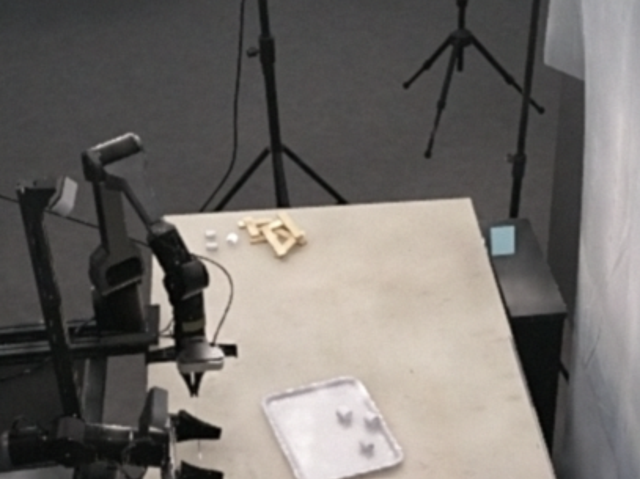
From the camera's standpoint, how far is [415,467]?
2417 mm

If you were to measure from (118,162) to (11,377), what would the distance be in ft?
1.680

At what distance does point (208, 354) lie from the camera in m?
2.416

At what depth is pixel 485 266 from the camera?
2927mm

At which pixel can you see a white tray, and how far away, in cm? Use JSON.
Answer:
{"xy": [308, 434], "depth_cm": 249.0}

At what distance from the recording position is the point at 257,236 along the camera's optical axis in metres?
3.017

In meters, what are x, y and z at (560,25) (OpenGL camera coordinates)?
(0.494, 0.438, -2.914)

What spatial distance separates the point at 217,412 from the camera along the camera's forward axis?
255.5 cm

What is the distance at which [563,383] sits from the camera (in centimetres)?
376.1

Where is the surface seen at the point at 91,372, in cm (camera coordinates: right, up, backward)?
(-43.4, -25.4, -268.9)

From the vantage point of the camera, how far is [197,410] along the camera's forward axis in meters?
2.560

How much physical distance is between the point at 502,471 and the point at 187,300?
2.012 ft

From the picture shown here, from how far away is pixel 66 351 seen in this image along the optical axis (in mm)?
2387

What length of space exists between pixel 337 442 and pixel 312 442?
44 millimetres

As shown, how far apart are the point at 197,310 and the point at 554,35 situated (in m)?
1.018
